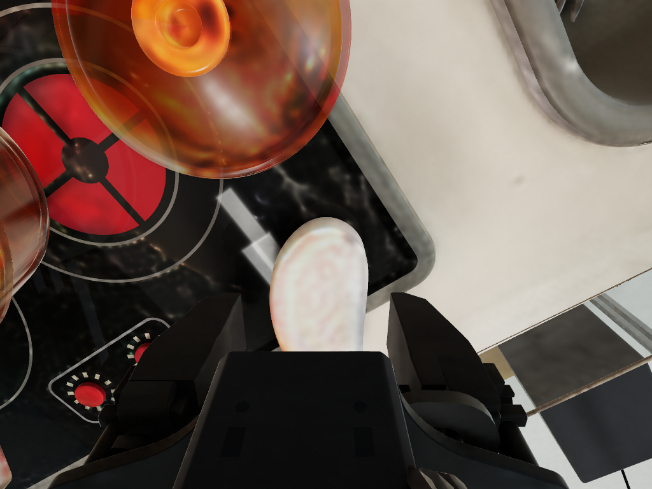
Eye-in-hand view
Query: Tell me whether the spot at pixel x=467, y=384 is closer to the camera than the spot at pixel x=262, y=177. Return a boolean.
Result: true
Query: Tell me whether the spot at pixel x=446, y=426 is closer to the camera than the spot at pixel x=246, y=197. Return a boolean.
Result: true
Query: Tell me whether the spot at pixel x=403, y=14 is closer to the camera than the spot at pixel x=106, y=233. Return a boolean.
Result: true
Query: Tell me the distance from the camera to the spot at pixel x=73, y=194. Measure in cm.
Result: 13.2 cm
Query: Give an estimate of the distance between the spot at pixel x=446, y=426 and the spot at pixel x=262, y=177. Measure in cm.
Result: 9.1 cm
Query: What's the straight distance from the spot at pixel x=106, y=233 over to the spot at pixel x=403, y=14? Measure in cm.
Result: 12.3 cm
